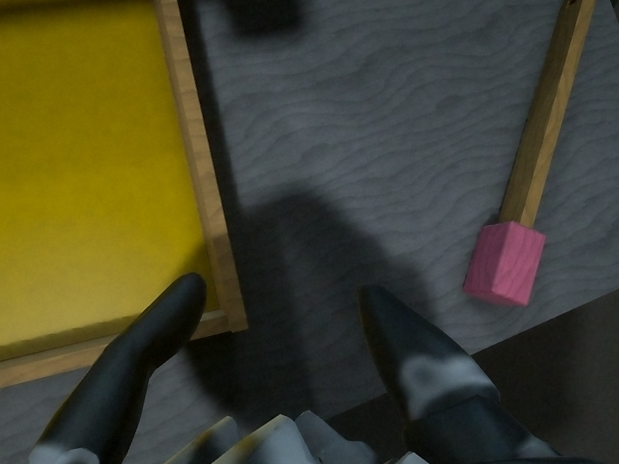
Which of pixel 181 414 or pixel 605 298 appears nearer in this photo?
pixel 181 414

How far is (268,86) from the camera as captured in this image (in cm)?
21.4

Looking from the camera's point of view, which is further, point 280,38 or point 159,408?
point 280,38

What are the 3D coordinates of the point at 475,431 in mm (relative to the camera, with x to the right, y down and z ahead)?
(27, 32, 88)

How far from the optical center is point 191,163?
18.0cm

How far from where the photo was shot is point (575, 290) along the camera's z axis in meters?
0.24

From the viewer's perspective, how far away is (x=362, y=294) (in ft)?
0.37

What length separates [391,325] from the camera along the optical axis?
0.10 meters

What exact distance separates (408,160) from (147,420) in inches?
5.72

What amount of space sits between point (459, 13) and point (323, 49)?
0.07 m

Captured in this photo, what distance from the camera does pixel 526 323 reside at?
233 millimetres

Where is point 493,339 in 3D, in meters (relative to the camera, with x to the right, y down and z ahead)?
(0.077, 0.045, 0.228)

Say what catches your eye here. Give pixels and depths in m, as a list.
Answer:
- wooden bar (506, 277): 0.207 m

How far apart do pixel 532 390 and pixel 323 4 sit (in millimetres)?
953

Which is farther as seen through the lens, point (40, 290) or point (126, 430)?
point (40, 290)

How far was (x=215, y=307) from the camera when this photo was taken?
0.19 meters

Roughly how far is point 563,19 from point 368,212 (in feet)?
0.41

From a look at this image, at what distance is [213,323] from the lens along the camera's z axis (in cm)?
16.4
